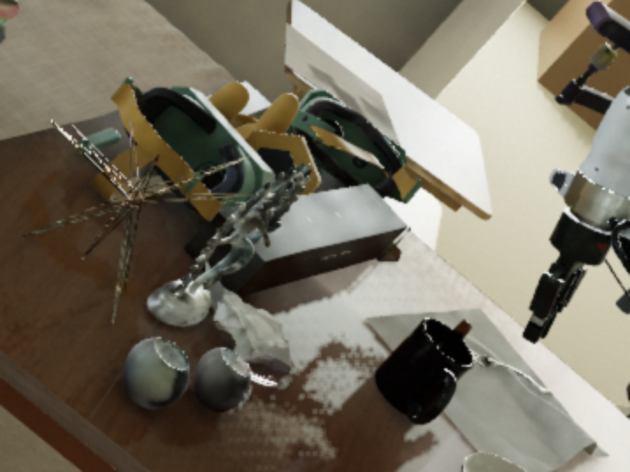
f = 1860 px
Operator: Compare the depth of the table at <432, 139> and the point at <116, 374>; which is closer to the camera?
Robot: The point at <116, 374>, I think.
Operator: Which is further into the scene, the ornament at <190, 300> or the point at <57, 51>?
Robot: It's the point at <57, 51>.
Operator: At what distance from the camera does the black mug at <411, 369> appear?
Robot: About 2.21 metres from the camera.
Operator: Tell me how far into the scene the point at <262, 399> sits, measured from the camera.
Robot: Approximately 2.03 metres.
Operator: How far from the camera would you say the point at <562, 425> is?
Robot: It's about 2.49 metres away.
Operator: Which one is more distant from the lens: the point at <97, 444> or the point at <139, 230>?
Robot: The point at <139, 230> is further.
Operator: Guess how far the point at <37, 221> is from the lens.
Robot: The camera is 1.98 metres from the point at <37, 221>.
